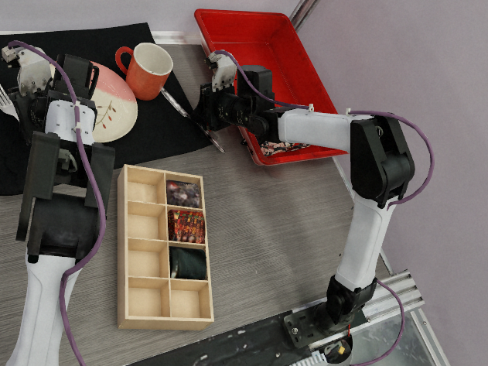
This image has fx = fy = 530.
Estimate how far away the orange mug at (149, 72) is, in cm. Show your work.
True span ≈ 10.6 cm
Edges: (136, 45), (159, 92)
Span in pixels = √((159 − 136)² + (92 − 45)²) = 52 px
Depth = focal length × true span / span in pixels = 530 × 10.6 / 52 = 108.0 cm
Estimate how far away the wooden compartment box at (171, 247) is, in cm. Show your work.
True span ≈ 16.8 cm
Edges: (117, 247), (208, 247)
Span in pixels = 208 − 117 = 91 px
Depth = focal length × true span / span in pixels = 530 × 16.8 / 91 = 97.8 cm
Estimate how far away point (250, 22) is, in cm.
136.9
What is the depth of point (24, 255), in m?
0.913
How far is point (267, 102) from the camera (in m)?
1.030
